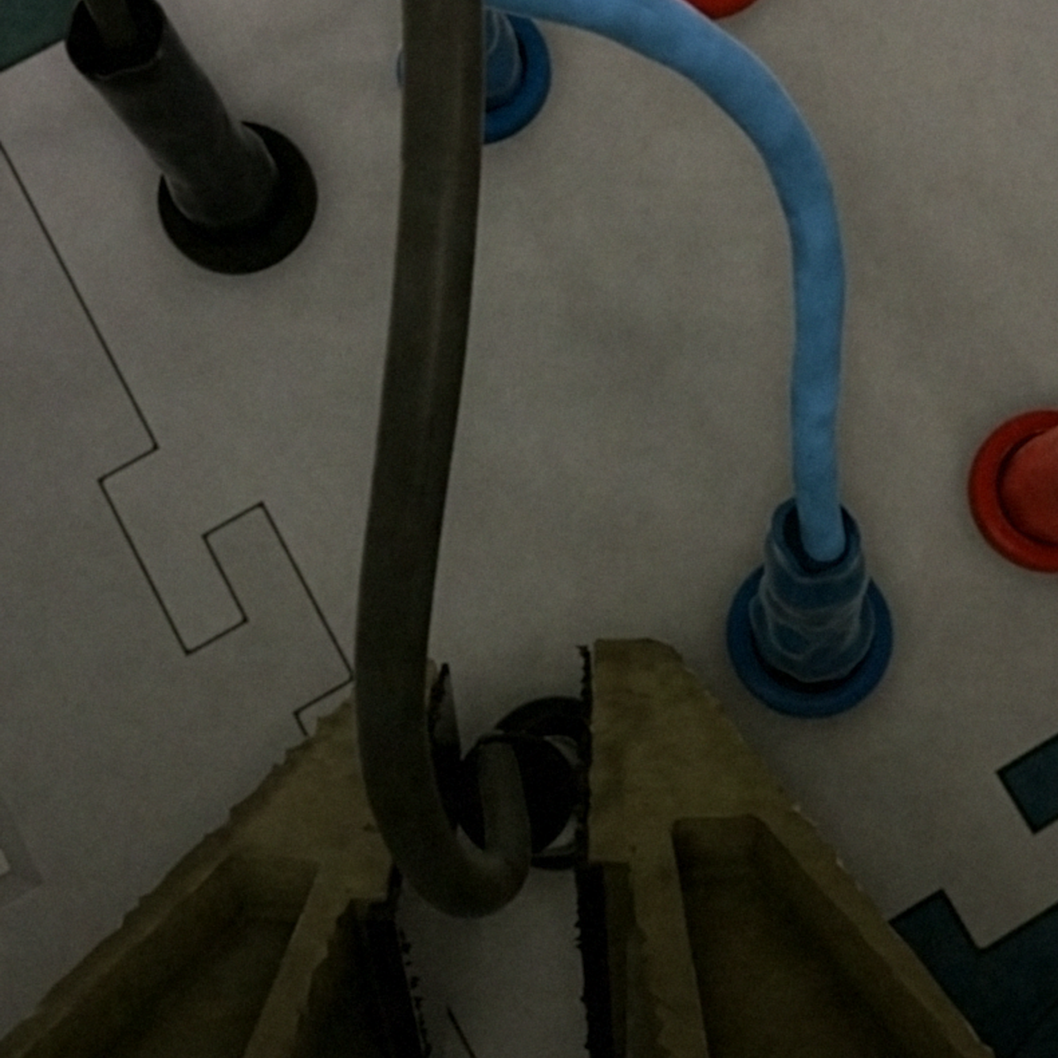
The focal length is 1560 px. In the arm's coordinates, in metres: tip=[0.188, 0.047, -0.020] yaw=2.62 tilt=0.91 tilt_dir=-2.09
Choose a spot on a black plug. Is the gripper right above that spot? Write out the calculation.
Black plug: pixel (188, 126)
Spot straight below the gripper: (561, 735)
Gap right in the picture ≈ -0.026 m
Gap up in the picture ≈ 0.043 m
Picture right, in the arm's axes = (cos(yaw), sin(yaw)) = (cos(2.62), sin(2.62)) = (-0.867, 0.498)
Picture up, in the arm's axes = (-sin(yaw), cos(yaw)) = (-0.498, -0.867)
Move = gap right * picture right + gap up * picture up = -0.026 * (-0.867, 0.498) + 0.043 * (-0.498, -0.867) = (0.001, -0.050) m
Target = tip + move = (0.188, 0.047) + (0.001, -0.050) = (0.189, -0.003) m
Distance to move = sqrt(0.001^2 + (-0.050)^2) = 0.050 m
Lined up (within 0.02 m)? 0.050 >= 0.02, so no
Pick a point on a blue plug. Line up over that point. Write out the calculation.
Blue plug: pixel (801, 632)
Spot straight below the gripper: (561, 735)
Gap right in the picture ≈ 0.018 m
Gap up in the picture ≈ 0.007 m
Picture right, in the arm's axes = (cos(yaw), sin(yaw)) = (cos(2.62), sin(2.62)) = (-0.867, 0.498)
Picture up, in the arm's axes = (-sin(yaw), cos(yaw)) = (-0.498, -0.867)
Move = gap right * picture right + gap up * picture up = 0.018 * (-0.867, 0.498) + 0.007 * (-0.498, -0.867) = (-0.019, 0.003) m
Target = tip + move = (0.188, 0.047) + (-0.019, 0.003) = (0.169, 0.050) m
Distance to move = sqrt((-0.019)^2 + 0.003^2) = 0.019 m
Already lined up (within 0.02 m)? 0.019 < 0.02, so yes
